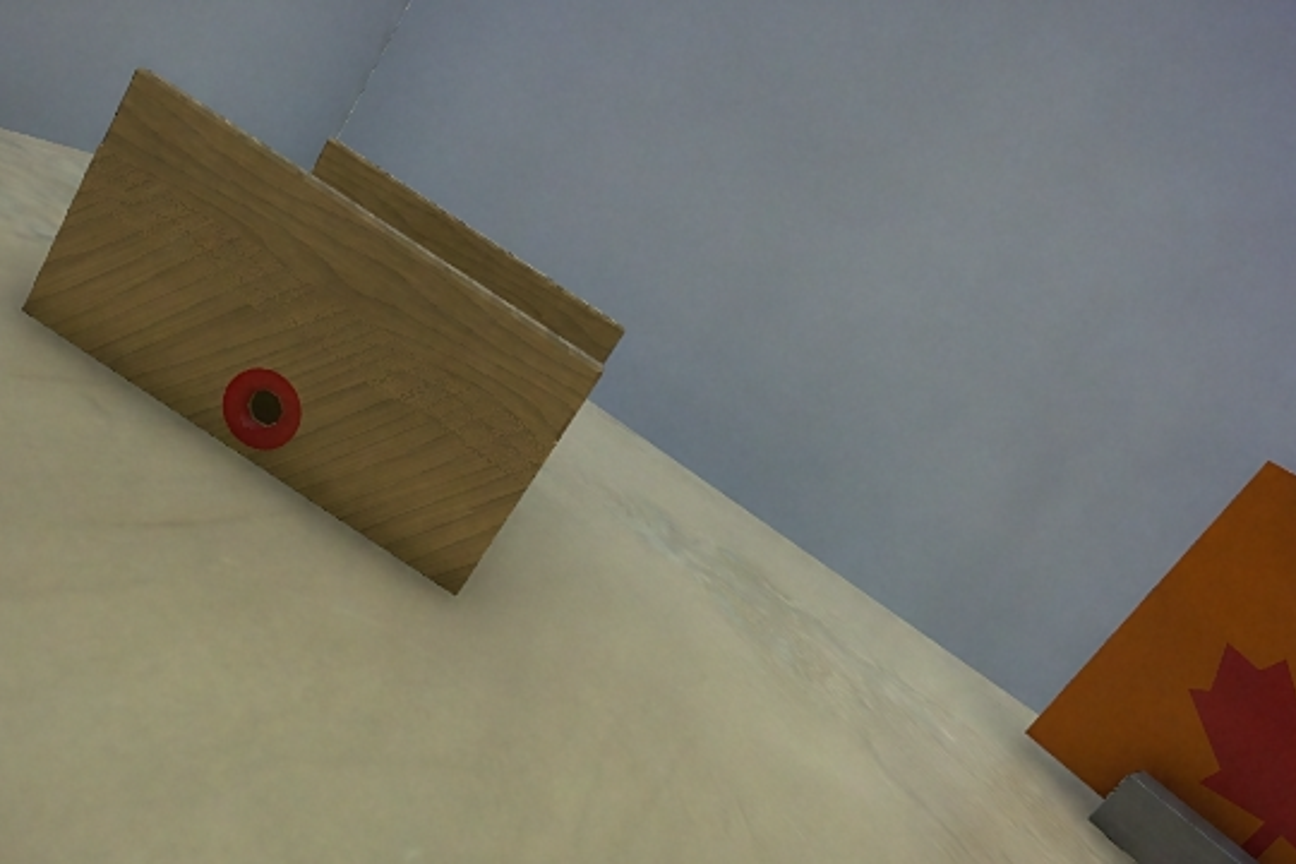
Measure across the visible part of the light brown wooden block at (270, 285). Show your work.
Physical size ≈ 10.7 cm
Edge pixels: (89, 167), (542, 463)
Size in the image = √((542 - 89)² + (463 - 167)²) = 541 px
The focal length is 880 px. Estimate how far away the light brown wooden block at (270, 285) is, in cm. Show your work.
Depth = focal length · physical size / size in the image = 880 · 10.7 / 541 = 17.4 cm
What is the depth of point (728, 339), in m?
0.472
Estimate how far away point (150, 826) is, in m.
0.096
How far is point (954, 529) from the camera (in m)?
0.447
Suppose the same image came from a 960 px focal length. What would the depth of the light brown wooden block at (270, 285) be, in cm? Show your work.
Depth = focal length · physical size / size in the image = 960 · 10.7 / 541 = 19.0 cm
